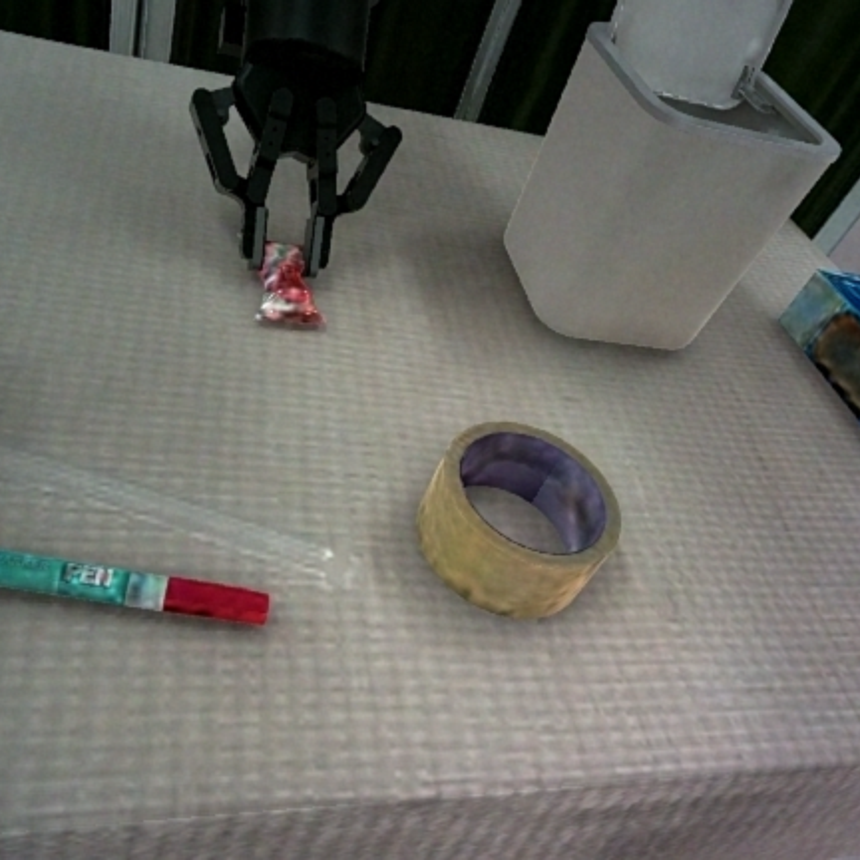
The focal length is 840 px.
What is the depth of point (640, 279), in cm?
55.0
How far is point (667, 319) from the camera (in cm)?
58.2
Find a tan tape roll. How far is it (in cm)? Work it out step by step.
Pixel: (478, 550)
Edge pixels: (432, 479), (600, 563)
Apparent span = √((600 − 432)² + (563 − 479)²) = 188 px
Actual span ≈ 8.7 cm
Distance = focal length × actual span / apparent span = 840 × 8.7 / 188 = 38.9 cm
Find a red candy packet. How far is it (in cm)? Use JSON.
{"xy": [297, 305], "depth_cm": 51.4}
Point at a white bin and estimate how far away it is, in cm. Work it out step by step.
Pixel: (661, 184)
Edge pixels: (553, 117), (790, 213)
Apparent span = √((790 − 553)² + (213 − 117)²) = 256 px
Actual span ≈ 16.4 cm
Distance = focal length × actual span / apparent span = 840 × 16.4 / 256 = 53.8 cm
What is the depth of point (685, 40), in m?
0.56
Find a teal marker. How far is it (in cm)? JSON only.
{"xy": [76, 576], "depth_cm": 34.1}
